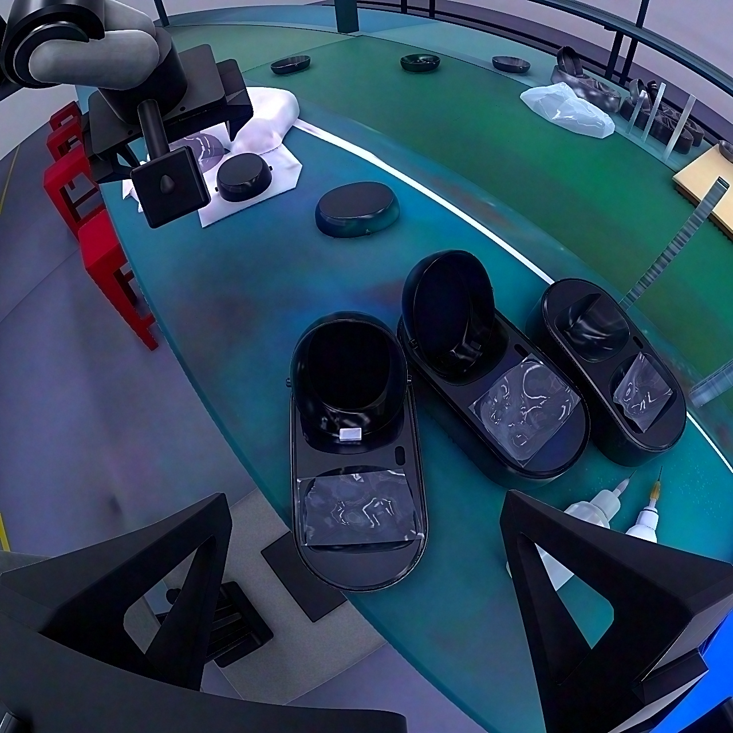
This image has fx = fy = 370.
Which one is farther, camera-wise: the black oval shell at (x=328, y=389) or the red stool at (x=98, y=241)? The red stool.
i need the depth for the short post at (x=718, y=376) 23.2cm.
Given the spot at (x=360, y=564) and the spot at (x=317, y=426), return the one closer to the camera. The spot at (x=360, y=564).
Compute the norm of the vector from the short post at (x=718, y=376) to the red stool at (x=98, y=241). 139.0cm.
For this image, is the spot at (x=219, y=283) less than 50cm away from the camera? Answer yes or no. Yes.
